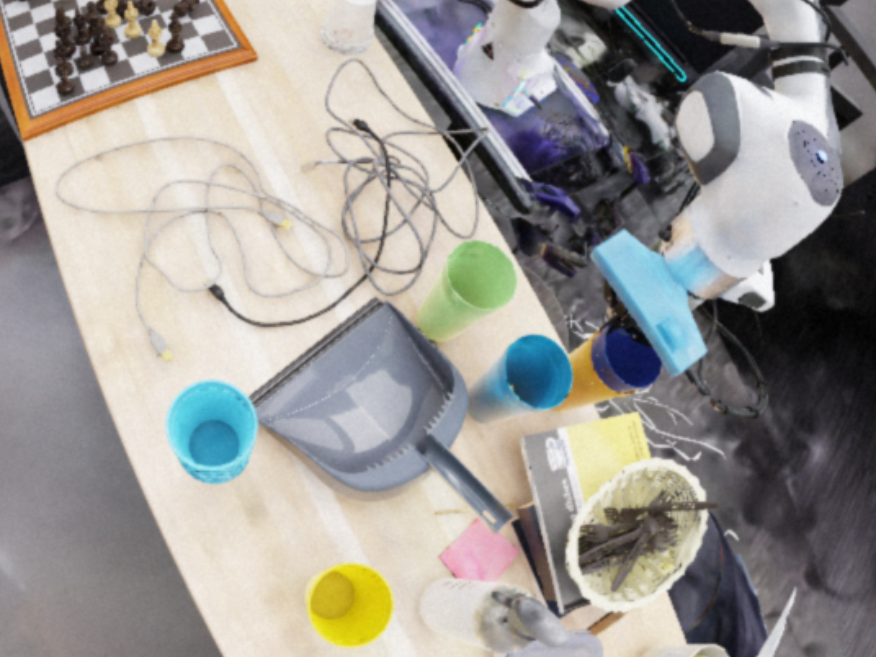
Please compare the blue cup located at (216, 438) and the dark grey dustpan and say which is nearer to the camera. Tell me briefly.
The blue cup is closer.

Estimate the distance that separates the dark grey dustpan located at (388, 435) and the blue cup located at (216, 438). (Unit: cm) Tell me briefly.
It's about 24.0 centimetres.

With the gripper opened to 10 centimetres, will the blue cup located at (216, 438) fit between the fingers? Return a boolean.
True

